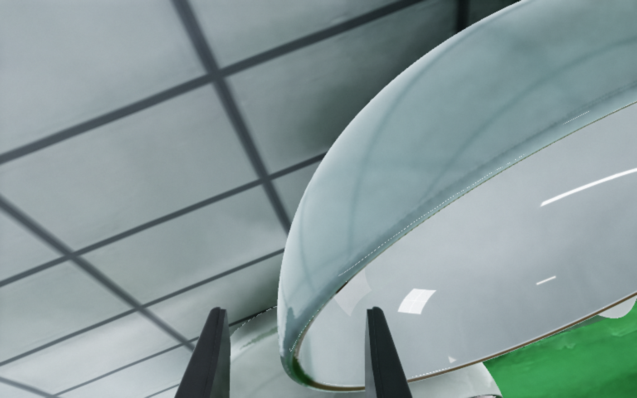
Q: What's the distance from my viewpoint to the surface at 635,0? Use inches.
A: 3.5in
Q: Distance of the surface at 265,206 from camera < 4in? Return a boolean.
A: false
Q: i need the depth for the surface at 181,159
Use inches.
A: 5.3in
Q: The surface at 84,162 or the surface at 157,344, which one's closer?
A: the surface at 84,162
Q: Give me the range from the camera to the surface at 360,381. Use inches.
A: 6.3in
Q: What's the depth to the surface at 226,160? Use inches.
A: 5.5in
